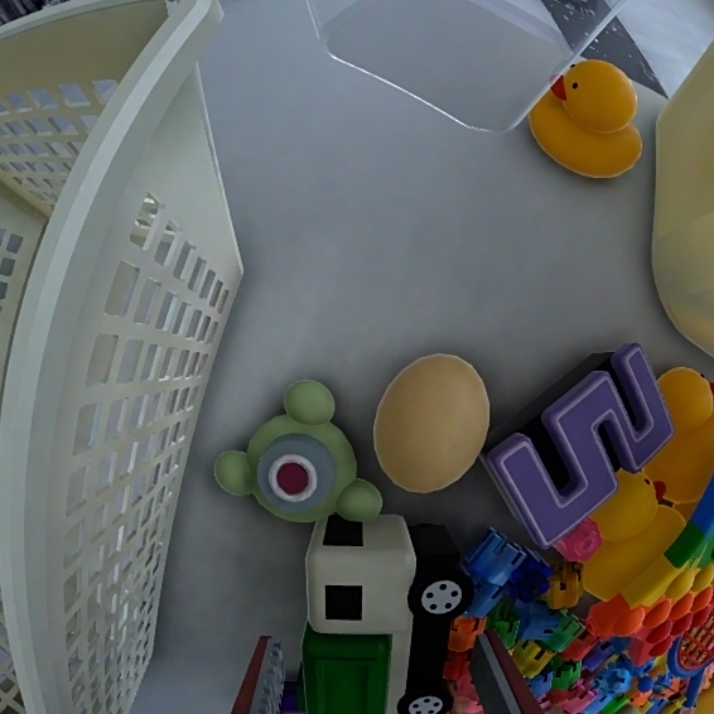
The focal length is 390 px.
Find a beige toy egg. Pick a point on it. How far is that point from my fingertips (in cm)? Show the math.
Where the fingertips would meet: pixel (379, 659), depth: about 10.7 cm
Beige toy egg: pixel (444, 420), depth: about 10.3 cm
Forward = object depth - fingertip depth = 10.3 - 10.7 = -0.4 cm
Right of the fingertips: about 1.6 cm
Down from the fingertips: about -8.1 cm
Total distance = sqrt(forward^2 + right^2 + down^2) = sqrt((-0.4)^2 + 1.6^2 + (-8.1)^2) = 8.3 cm
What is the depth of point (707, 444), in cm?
10.3
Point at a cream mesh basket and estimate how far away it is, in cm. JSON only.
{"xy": [117, 404], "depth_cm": 13.9}
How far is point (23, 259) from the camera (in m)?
0.13
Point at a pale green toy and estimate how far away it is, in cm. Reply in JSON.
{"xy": [314, 452], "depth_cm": 12.0}
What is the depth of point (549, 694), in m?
0.13
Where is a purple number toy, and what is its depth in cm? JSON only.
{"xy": [596, 410], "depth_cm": 10.6}
